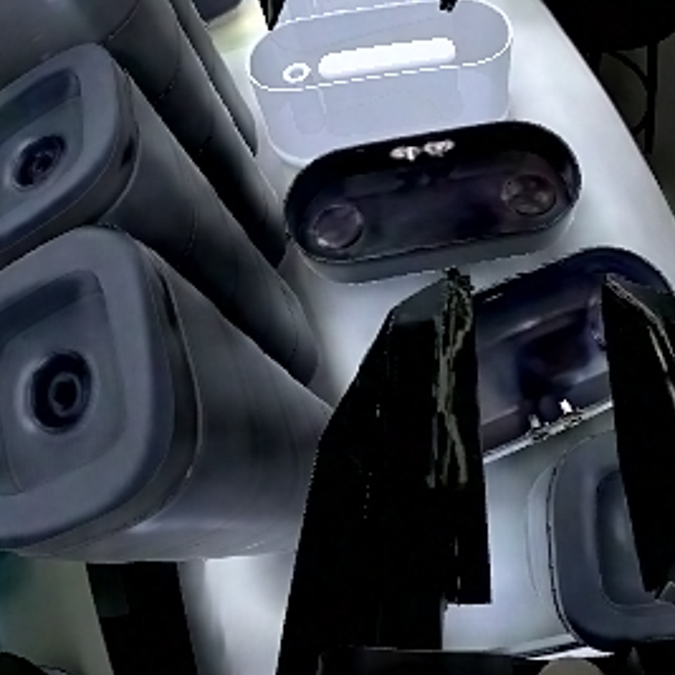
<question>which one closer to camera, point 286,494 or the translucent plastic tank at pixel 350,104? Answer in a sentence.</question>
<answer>Point 286,494 is nearer the lens.</answer>
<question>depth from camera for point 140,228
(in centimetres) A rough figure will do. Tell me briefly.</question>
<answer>About 18 centimeters.</answer>
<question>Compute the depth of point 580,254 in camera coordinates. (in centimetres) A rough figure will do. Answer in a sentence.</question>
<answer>The camera is 30 centimeters from point 580,254.</answer>
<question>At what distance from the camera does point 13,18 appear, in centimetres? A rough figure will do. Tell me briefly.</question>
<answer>16 centimeters, roughly.</answer>
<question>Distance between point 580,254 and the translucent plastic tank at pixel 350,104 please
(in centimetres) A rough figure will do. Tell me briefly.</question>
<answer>roughly 16 centimeters</answer>
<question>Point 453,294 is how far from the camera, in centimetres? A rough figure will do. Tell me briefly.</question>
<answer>9 centimeters, roughly.</answer>
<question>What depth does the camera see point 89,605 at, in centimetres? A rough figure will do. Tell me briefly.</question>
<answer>Looks like 22 centimeters.</answer>
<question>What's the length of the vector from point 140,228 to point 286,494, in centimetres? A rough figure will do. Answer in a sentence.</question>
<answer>I get 10 centimeters.</answer>
